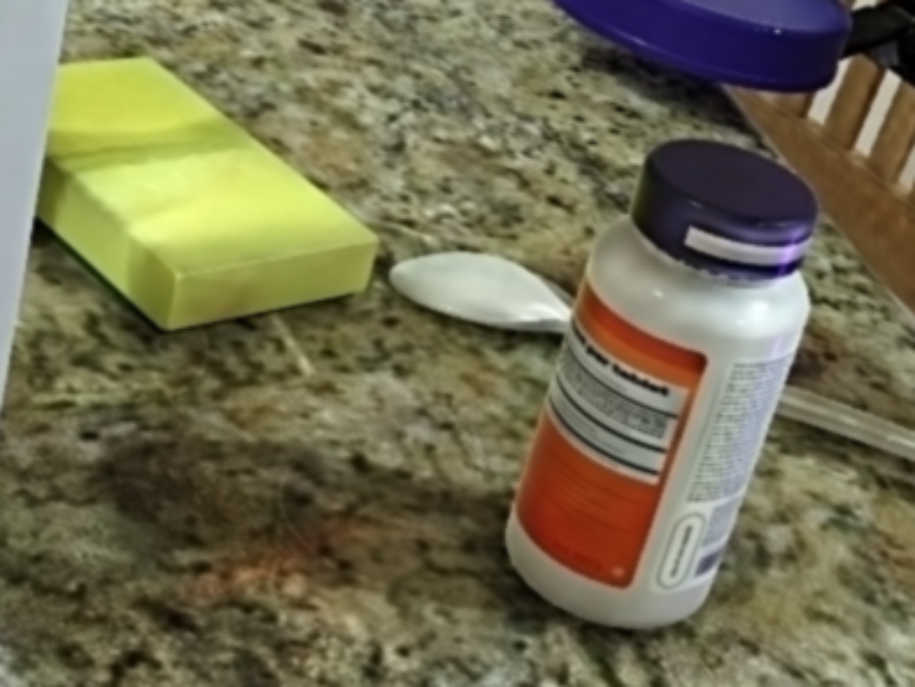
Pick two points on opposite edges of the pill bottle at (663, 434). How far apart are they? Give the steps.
Actual size ≈ 4.9 cm
Endpoints: (547, 396), (754, 465)
Size in pixels = √((754 - 547)² + (465 - 396)²) = 218 px
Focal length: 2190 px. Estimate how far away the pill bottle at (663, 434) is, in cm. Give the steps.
Distance = focal length · actual size / size in pixels = 2190 · 4.9 / 218 = 49.2 cm
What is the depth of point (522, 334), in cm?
61.1
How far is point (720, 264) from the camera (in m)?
0.462
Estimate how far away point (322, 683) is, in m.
0.454
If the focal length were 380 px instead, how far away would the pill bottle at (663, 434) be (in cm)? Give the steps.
Distance = focal length · actual size / size in pixels = 380 · 4.9 / 218 = 8.5 cm
